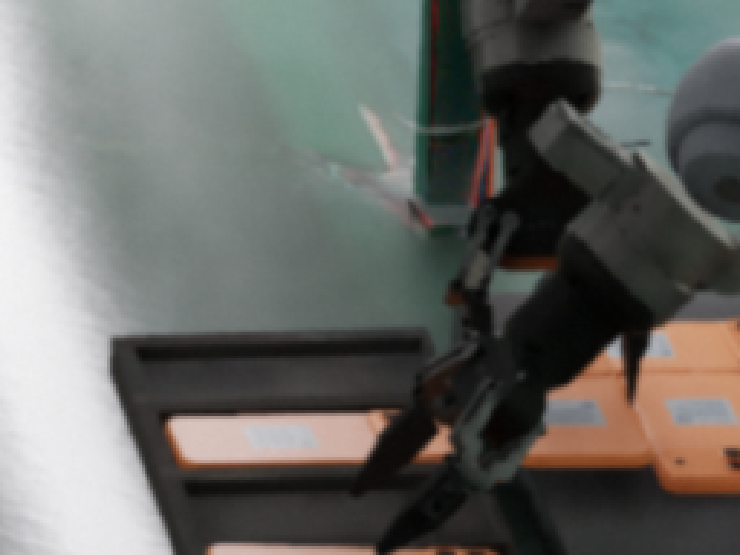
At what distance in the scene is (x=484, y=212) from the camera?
412.2cm

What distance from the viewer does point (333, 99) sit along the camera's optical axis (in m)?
4.816

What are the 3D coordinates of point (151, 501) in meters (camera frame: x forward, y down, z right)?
(4.087, 0.126, -0.123)

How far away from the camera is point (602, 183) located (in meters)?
3.855

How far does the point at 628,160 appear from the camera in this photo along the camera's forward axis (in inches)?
152.05

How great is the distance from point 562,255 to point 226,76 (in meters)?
1.001

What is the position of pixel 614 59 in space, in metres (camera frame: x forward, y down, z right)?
(4.934, -0.148, 0.166)

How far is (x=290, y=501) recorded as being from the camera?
159.86 inches

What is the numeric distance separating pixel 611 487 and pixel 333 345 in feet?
0.930

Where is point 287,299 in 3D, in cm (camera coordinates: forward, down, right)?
(442.8, 1.3, -5.0)

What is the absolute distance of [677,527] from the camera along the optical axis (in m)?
4.016

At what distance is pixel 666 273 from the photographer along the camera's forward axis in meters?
3.868

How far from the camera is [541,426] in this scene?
3.870 metres

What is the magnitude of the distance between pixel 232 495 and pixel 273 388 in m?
0.178

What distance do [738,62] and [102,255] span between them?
739mm

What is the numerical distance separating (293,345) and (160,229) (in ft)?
0.923

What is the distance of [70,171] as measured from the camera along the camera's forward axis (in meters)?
4.642
